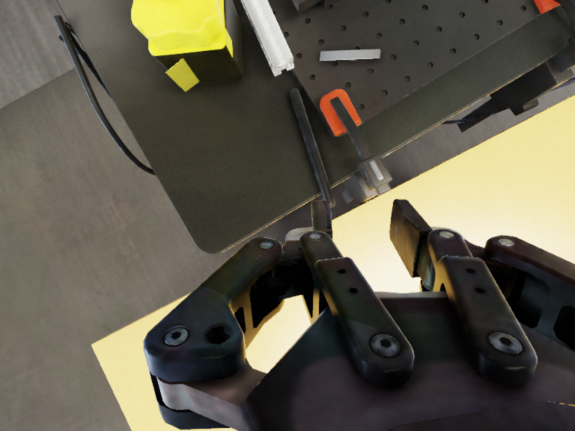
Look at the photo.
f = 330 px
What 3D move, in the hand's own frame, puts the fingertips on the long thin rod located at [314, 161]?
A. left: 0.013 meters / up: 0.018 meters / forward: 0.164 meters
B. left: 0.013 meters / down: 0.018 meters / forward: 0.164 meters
B
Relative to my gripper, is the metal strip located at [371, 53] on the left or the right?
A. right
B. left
A
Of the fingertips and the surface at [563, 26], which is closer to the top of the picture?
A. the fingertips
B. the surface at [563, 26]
B
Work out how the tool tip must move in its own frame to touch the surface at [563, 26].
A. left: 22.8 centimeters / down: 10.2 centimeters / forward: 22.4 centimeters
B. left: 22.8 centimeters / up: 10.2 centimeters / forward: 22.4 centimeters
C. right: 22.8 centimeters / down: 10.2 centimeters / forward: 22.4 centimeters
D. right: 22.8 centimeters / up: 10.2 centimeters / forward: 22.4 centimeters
D
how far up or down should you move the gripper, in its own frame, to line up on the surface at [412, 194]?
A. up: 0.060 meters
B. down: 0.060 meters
B
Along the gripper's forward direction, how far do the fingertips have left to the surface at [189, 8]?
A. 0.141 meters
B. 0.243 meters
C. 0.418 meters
A
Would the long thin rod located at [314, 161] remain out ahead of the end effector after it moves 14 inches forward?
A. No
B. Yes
A
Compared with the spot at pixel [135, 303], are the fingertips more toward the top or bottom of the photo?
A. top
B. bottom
A
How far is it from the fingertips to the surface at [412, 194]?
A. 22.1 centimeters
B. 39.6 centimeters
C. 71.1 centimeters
A
